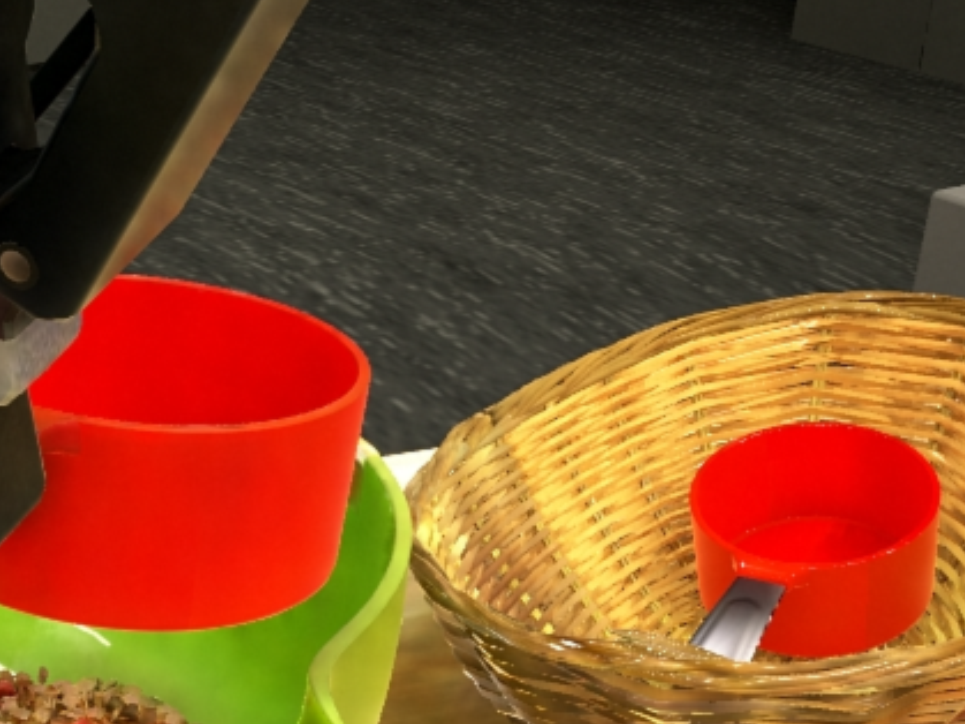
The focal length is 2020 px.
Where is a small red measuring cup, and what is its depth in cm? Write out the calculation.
Position in the image: (839, 579)
Endpoints: (693, 541), (937, 541)
Size in pixels = 937 - 693 = 244 px
Actual size ~ 5.9 cm
Distance from the camera = focal length * actual size / size in pixels = 2020 * 5.9 / 244 = 48.8 cm
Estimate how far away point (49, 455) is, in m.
0.29
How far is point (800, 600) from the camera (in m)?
0.50
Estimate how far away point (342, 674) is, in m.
0.35
